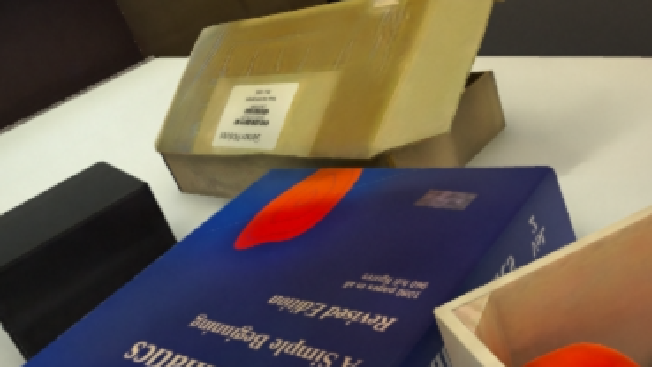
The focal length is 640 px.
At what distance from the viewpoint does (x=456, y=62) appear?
0.366 metres

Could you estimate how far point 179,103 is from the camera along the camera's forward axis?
541 millimetres

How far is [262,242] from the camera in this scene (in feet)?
1.066

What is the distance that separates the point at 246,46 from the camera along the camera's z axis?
508 millimetres

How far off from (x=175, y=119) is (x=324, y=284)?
1.014 ft

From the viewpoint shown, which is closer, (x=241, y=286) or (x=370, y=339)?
(x=370, y=339)

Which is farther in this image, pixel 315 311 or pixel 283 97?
pixel 283 97

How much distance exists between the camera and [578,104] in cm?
44.7

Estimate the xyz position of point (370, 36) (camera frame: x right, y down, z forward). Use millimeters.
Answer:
(27, -94, 417)

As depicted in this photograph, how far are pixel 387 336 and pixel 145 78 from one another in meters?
1.112

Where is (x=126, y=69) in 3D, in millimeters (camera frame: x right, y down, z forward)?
(-445, -254, 1413)

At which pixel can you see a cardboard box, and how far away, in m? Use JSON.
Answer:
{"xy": [401, 113], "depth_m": 0.370}

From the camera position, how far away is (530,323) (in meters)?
0.208

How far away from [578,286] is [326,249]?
0.118 metres

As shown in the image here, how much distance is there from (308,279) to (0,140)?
114.5cm

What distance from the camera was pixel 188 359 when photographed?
25.4 cm

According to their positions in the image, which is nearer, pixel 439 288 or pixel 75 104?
pixel 439 288

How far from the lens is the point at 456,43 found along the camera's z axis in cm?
37.1
